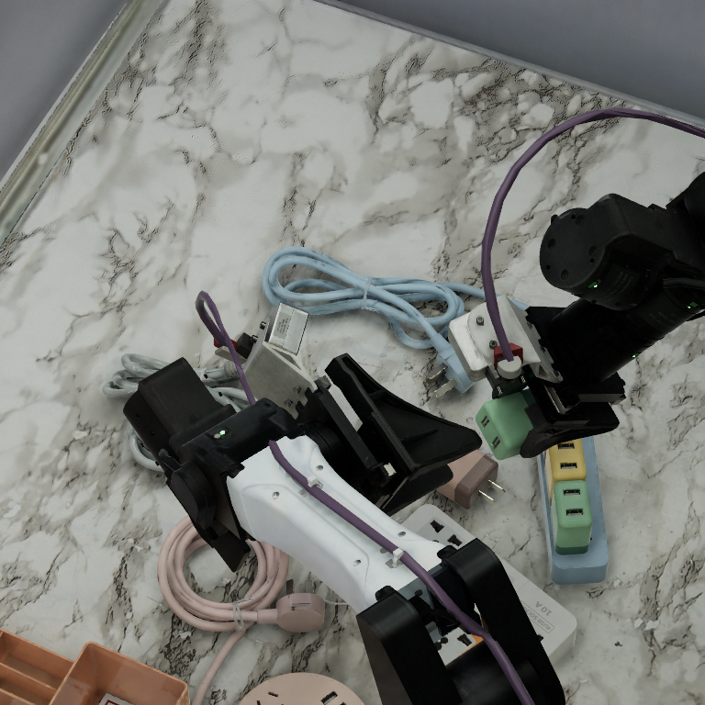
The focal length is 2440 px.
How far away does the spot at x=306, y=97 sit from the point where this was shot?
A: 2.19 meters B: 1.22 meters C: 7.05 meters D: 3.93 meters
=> A
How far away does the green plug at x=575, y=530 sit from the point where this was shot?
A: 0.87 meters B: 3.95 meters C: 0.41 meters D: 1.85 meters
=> D
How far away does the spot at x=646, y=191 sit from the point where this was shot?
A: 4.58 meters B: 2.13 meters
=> B
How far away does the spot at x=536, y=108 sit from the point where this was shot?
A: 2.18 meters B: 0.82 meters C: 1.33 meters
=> A
